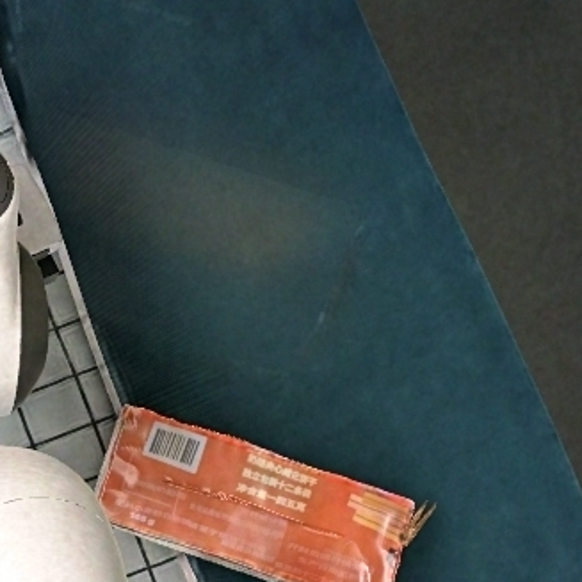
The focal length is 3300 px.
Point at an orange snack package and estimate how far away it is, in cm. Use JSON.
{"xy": [194, 474], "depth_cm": 236.2}
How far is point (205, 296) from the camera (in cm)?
244.3
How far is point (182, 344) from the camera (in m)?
2.436
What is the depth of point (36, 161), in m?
2.462
